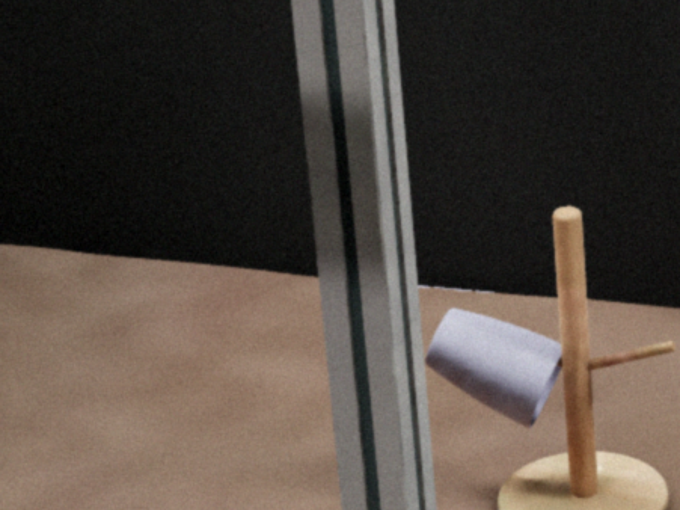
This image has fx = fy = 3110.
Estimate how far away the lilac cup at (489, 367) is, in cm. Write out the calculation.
Physical span ≈ 7.0 cm
Edges: (475, 398), (511, 324)
Span in the image = √((511 − 475)² + (398 − 324)²) = 82 px
Depth = focal length × physical span ÷ span in the image = 3110 × 7.0 ÷ 82 = 265.5 cm
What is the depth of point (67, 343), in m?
3.016
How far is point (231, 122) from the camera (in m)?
3.078
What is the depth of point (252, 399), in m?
2.897
